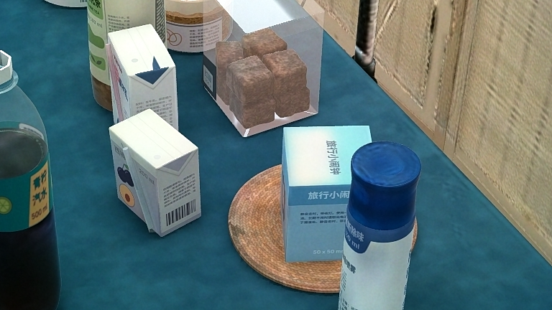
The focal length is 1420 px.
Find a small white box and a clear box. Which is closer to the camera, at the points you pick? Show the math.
Small white box: at (159, 155), depth ≈ 110.4 cm
Clear box: at (277, 74), depth ≈ 121.9 cm
Depths: 110.4 < 121.9
Answer: small white box
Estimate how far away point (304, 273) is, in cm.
112.1
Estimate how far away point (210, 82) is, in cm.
127.8
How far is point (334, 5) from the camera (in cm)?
240.9
